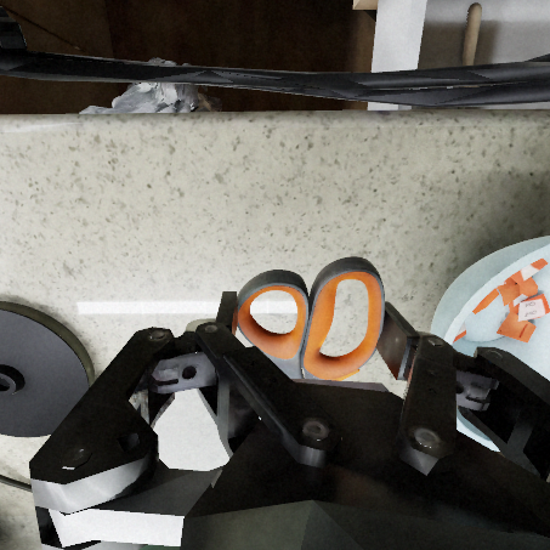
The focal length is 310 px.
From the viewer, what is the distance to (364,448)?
74 mm

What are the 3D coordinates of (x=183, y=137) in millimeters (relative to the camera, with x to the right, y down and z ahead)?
(-70, -105, 233)

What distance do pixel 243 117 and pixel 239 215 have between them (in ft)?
0.244

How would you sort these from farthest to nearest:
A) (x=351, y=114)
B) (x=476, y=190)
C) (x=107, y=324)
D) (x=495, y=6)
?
(x=495, y=6)
(x=107, y=324)
(x=476, y=190)
(x=351, y=114)

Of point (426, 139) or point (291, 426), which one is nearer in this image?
point (291, 426)

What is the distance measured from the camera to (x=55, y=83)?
0.585 metres

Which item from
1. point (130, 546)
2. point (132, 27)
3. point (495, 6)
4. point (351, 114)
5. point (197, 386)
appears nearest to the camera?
point (130, 546)

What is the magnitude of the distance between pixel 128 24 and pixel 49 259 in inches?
38.71

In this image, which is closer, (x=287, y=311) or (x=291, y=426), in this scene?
(x=291, y=426)

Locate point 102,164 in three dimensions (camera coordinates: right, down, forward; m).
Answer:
(-0.135, -0.087, 0.237)

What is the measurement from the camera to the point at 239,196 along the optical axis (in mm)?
251

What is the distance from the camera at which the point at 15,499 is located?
37.7 cm

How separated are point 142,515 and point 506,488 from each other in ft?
0.256

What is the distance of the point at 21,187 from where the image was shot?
0.240 metres

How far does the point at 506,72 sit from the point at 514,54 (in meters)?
0.370

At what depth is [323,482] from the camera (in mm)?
63

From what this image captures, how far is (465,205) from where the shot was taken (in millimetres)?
262

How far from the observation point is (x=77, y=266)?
0.267 meters

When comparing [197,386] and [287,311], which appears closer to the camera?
[197,386]

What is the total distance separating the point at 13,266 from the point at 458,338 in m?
0.409

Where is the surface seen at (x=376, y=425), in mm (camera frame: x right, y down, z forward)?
(26, 39, 82)

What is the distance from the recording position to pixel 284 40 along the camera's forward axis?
0.922 m

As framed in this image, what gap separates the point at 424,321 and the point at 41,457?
307mm
